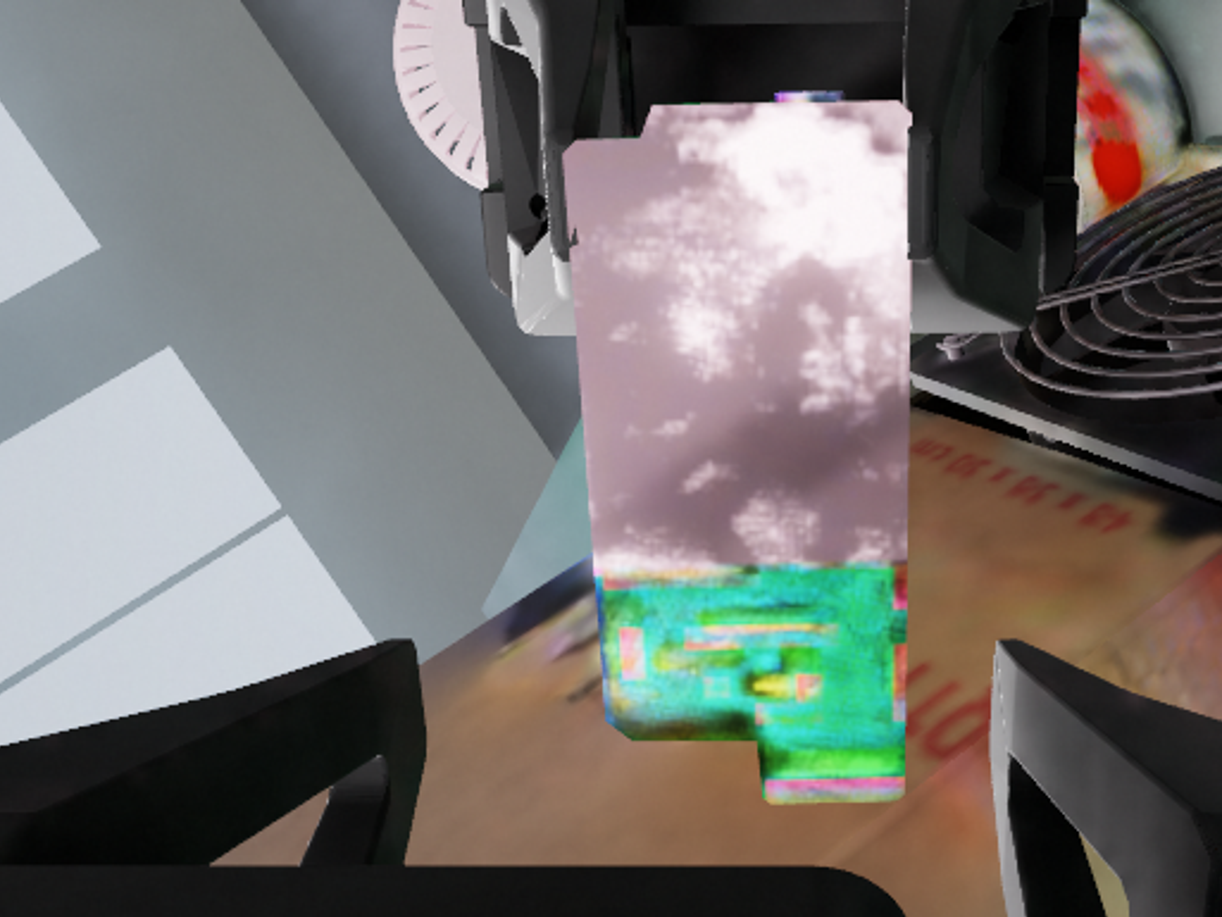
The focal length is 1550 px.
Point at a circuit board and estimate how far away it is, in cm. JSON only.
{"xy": [684, 236], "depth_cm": 17.8}
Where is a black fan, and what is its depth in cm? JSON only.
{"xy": [1208, 334], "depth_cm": 36.4}
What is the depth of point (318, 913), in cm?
8.5
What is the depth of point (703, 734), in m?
0.204
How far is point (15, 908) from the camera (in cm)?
8.5
